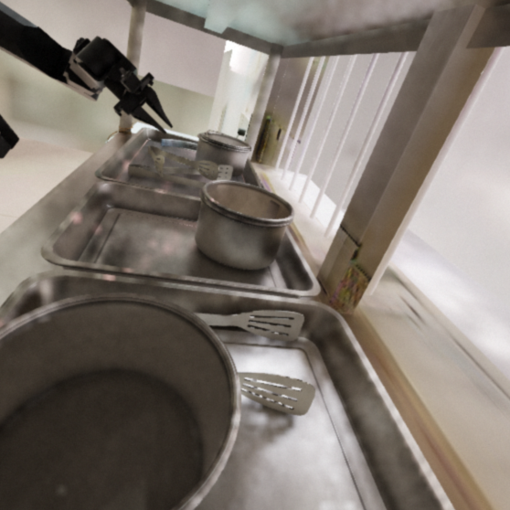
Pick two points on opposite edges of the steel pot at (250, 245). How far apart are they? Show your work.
Actual span ≈ 15.3 cm
Opposite edges: (197, 220), (278, 248)
Apparent span = √((278 − 197)² + (248 − 220)²) = 86 px
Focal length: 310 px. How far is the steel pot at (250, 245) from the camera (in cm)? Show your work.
Depth = focal length × actual span / apparent span = 310 × 15.3 / 86 = 55.2 cm
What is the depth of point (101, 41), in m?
0.593
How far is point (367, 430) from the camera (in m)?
0.321
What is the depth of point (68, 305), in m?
0.251
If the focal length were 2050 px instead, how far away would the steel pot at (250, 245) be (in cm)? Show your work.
Depth = focal length × actual span / apparent span = 2050 × 15.3 / 86 = 364.7 cm
